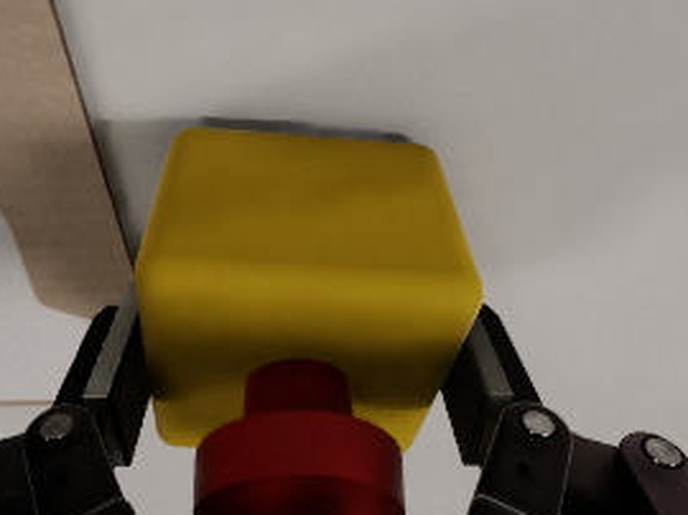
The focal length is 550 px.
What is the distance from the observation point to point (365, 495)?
99 millimetres

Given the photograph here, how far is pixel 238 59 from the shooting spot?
0.128m

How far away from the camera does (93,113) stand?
0.134 metres

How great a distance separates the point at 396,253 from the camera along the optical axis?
4.39 inches

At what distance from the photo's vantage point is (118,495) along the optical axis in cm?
8.5

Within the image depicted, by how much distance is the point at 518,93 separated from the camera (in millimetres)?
143

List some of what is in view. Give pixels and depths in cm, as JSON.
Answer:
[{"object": "stop button box", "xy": [268, 360], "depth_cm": 11.8}]

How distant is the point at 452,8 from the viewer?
12.5 cm

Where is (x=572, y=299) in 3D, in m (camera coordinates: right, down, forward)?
(0.078, 0.013, 0.205)

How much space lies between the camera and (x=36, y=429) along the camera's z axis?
0.093m
